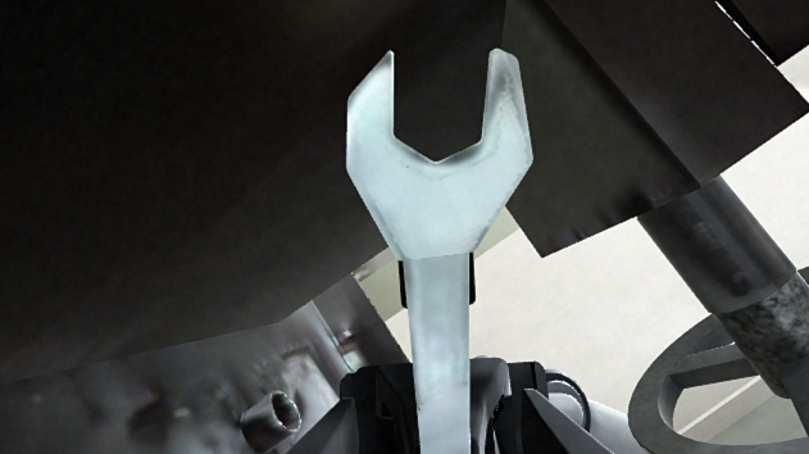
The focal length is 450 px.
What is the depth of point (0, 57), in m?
0.060
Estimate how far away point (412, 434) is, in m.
0.137
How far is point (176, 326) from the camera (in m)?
0.206
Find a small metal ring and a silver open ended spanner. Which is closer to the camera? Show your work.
Small metal ring: pixel (280, 414), depth ≈ 26.6 cm
Silver open ended spanner: pixel (454, 214), depth ≈ 10.5 cm
Compare the depths: 10.5 < 26.6
Closer to the camera: silver open ended spanner
